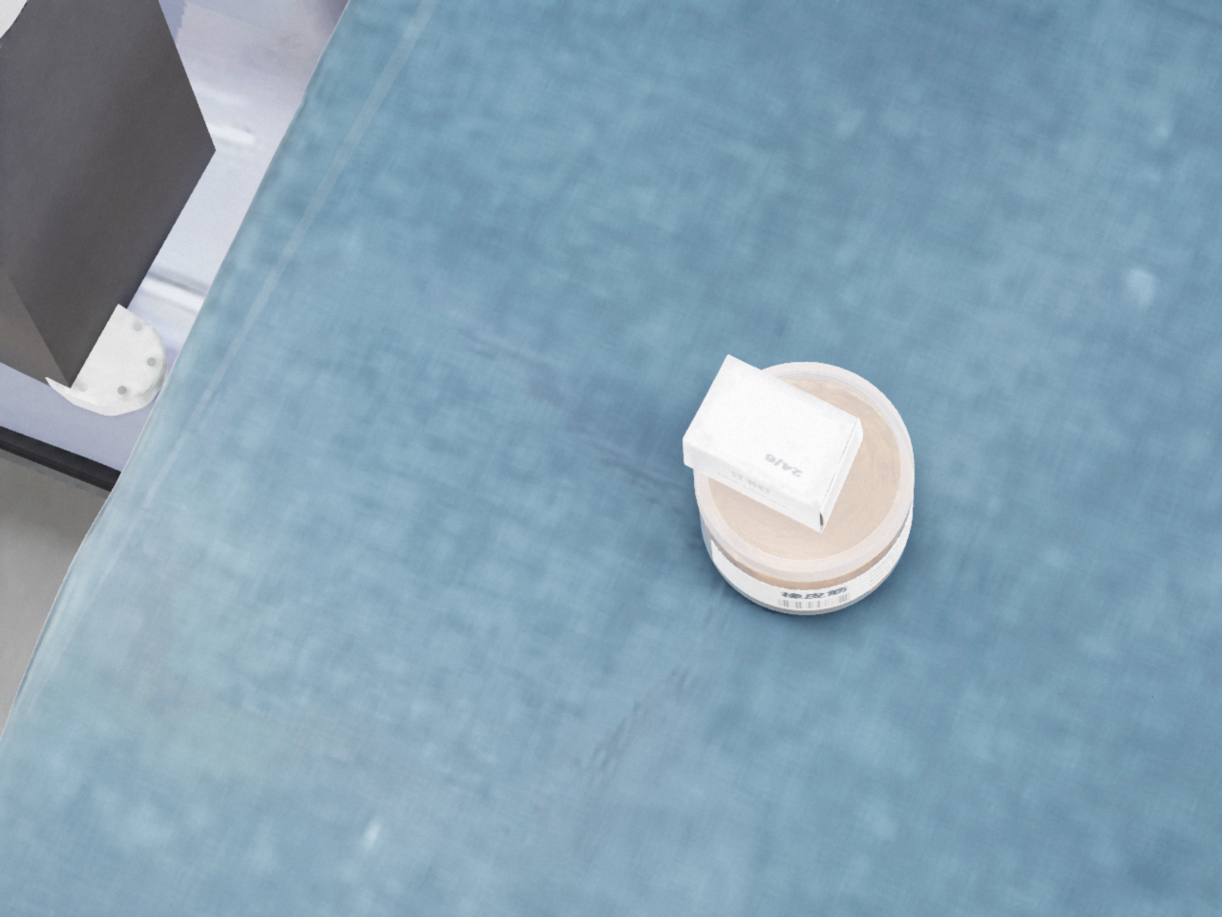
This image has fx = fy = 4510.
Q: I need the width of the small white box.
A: 0.2 ft
